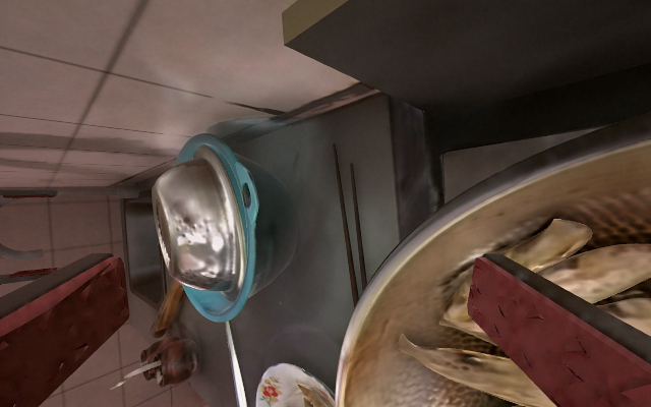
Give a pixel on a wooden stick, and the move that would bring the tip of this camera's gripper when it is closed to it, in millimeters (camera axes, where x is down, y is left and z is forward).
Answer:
[176, 290], offset (170, 322, 529)

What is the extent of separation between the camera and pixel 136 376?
1.066 meters

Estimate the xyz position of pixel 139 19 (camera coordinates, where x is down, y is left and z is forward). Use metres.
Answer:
(-0.097, 0.099, 0.145)

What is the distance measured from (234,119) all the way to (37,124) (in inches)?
8.23

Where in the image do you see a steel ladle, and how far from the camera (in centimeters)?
(237, 381), 46.7 centimeters

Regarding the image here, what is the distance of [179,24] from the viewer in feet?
0.495

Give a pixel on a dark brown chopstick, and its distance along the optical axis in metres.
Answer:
[347, 242], 0.296 metres

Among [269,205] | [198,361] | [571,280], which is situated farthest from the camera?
[198,361]

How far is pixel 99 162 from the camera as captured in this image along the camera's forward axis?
1.764ft

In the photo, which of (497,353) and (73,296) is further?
(497,353)

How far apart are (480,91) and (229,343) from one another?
0.518 metres

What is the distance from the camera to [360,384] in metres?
0.187

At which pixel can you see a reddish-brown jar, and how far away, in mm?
[178, 369], 559 mm

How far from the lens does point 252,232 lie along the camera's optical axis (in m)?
0.254

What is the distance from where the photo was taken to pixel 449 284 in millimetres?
182

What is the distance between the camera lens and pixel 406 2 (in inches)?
4.75

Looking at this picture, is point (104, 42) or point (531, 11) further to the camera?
point (104, 42)

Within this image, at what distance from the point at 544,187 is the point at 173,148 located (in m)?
0.490

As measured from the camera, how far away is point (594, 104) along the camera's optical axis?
0.221 m

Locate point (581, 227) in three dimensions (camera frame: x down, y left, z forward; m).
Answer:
(0.012, -0.126, 0.135)

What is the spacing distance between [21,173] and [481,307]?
0.909 m
